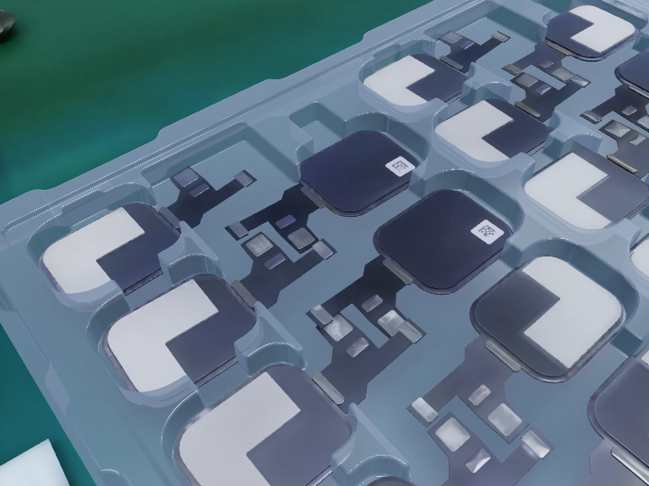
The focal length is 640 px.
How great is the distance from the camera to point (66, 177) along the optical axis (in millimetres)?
275

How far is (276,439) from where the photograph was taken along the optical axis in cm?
18.2

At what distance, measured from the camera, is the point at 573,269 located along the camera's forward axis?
8.69 inches

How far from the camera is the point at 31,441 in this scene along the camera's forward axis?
0.648 feet

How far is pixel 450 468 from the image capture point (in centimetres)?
17.7

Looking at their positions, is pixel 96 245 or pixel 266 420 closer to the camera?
pixel 266 420

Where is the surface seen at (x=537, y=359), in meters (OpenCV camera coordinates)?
(0.066, 0.036, 0.199)

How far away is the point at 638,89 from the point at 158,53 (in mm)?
236

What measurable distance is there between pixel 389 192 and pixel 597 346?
9.2cm

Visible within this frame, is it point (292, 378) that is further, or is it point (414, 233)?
point (414, 233)

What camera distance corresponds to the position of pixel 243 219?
0.24 metres

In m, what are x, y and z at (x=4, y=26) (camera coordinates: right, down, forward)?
(-0.171, -0.116, 0.342)

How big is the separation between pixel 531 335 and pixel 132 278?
0.440 ft

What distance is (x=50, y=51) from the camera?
33.9 cm

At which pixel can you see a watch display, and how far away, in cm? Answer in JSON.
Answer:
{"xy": [170, 330], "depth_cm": 20.6}

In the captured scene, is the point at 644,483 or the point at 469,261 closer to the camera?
the point at 644,483

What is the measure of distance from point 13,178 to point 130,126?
0.181 ft

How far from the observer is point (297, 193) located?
24.8 centimetres
